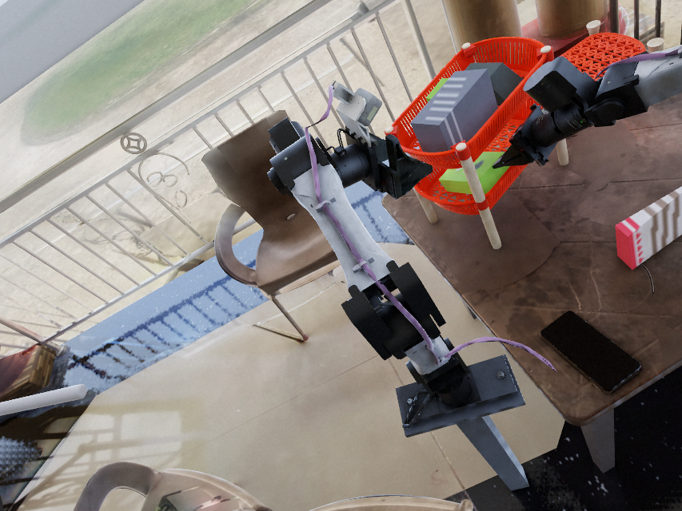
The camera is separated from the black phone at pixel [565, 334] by 0.9 m.
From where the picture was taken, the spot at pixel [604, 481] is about 1.2 m away.
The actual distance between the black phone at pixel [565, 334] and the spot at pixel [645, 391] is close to 0.7 m.
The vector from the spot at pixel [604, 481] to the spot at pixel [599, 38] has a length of 1.2 m.
